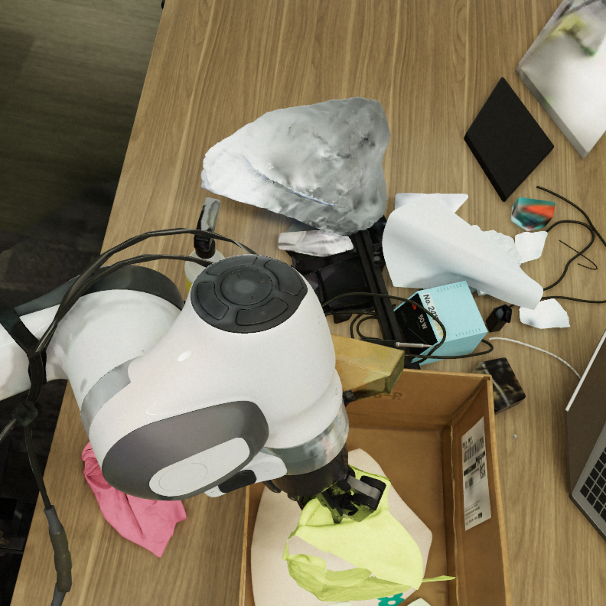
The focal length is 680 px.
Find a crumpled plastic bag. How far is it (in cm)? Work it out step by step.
Pixel: (313, 156)
Endpoints: (286, 108), (313, 258)
Size in pixels = √((313 − 286)² + (258 − 108)²) = 152 px
Actual size ≈ 27.9 cm
Distance from the camera = focal length × actual size / size in pixels = 680 × 27.9 / 152 = 124.8 cm
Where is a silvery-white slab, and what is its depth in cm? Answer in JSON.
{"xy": [568, 58], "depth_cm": 161.8}
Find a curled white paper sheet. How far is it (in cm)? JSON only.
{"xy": [435, 259], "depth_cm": 125.2}
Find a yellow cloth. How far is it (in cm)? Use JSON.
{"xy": [381, 549], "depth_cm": 69.0}
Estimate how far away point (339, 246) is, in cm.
133.7
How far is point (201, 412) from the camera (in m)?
0.421
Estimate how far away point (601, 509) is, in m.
1.211
